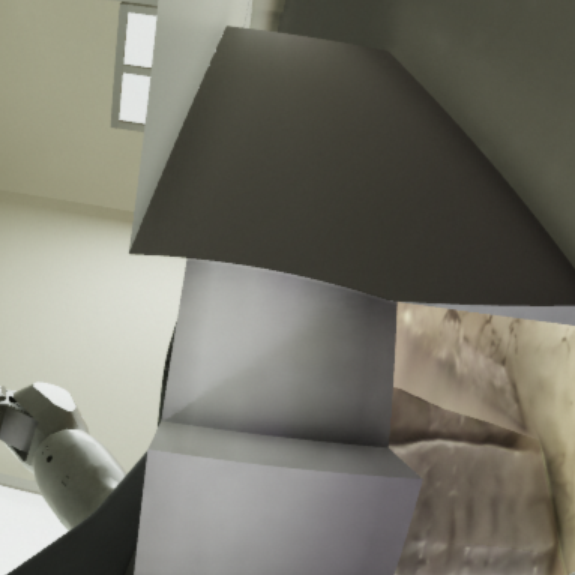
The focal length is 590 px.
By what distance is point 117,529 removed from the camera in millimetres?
68

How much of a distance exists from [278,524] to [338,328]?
0.016 metres

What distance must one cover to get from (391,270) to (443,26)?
3.0 cm

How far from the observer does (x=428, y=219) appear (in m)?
0.023

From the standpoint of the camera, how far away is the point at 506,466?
1.293m

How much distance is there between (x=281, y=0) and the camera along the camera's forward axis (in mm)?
281

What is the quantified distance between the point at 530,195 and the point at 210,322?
2.5cm

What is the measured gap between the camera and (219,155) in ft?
0.082

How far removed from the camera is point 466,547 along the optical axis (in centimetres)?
110.8

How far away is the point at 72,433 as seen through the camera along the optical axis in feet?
2.258

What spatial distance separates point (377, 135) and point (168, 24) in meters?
0.016

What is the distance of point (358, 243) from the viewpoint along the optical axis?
2.0 cm

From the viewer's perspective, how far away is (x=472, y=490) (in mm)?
1222

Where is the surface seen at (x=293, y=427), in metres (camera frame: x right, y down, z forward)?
(0.001, 0.010, 0.042)

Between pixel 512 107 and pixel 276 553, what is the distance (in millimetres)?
30

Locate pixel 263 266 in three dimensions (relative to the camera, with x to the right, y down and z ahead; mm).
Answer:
(-1, -1, 18)

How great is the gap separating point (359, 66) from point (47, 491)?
2.269 feet

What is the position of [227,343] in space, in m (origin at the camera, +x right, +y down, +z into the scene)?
(-0.004, 0.004, 0.043)
